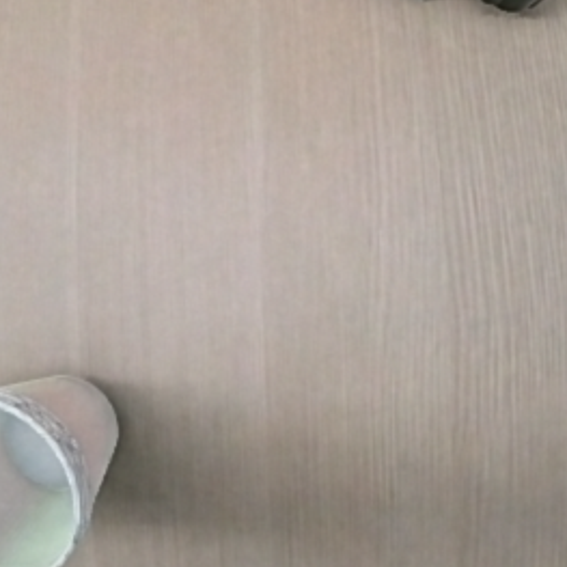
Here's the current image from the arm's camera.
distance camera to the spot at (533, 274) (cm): 32.3
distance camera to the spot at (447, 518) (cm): 32.4
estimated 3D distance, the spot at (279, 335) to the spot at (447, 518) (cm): 12.7
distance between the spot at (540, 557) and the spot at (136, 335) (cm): 23.8
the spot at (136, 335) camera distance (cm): 32.3
